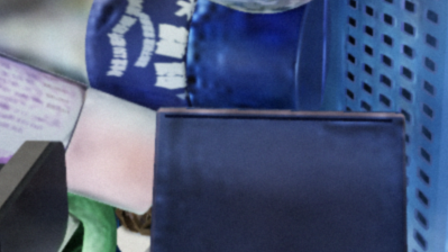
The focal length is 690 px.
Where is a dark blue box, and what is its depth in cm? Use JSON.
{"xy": [240, 194], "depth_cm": 14.5}
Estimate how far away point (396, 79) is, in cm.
24.4
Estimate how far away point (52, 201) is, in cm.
13.5
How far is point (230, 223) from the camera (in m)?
0.144
